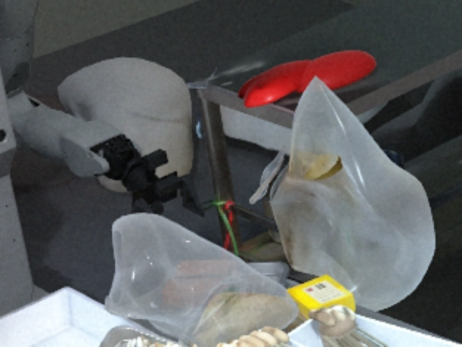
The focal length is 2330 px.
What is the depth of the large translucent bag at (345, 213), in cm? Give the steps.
True size ≈ 33.6 cm
Opposite edges: (290, 157), (416, 286)
Apparent size = sqrt((416 - 290)^2 + (286 - 157)^2) = 180 px
Depth = focal length * true size / apparent size = 2330 * 33.6 / 180 = 434.9 cm
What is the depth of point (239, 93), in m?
4.528
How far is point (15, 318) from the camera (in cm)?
440.4
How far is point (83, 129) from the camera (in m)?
4.639
